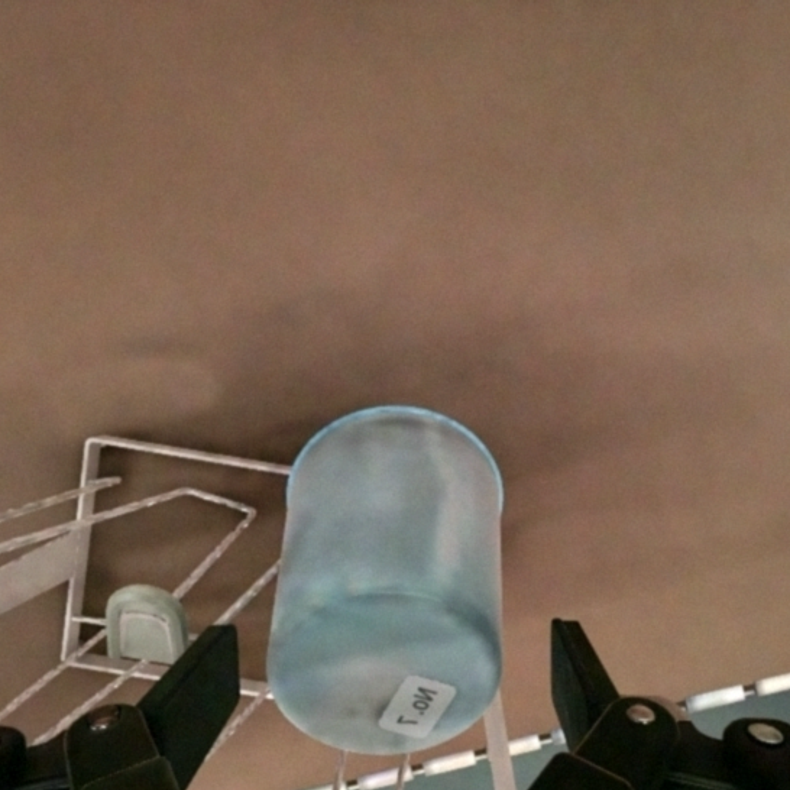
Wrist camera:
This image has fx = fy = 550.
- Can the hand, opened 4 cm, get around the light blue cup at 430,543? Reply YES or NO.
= NO
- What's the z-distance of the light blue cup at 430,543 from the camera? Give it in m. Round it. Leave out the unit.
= 0.16
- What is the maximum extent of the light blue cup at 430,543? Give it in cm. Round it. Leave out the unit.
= 12
